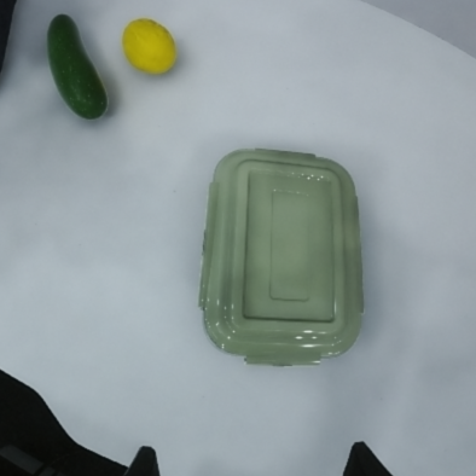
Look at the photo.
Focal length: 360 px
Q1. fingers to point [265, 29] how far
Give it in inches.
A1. Approx. 16 inches

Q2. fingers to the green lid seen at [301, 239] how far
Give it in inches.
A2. Approx. 6 inches

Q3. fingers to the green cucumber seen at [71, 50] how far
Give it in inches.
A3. Approx. 14 inches

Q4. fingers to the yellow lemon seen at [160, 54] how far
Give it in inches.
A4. Approx. 13 inches

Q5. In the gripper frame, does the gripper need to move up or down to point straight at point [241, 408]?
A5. Down

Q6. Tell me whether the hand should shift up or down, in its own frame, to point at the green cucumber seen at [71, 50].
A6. Up

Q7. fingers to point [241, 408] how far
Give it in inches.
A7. Approx. 6 inches

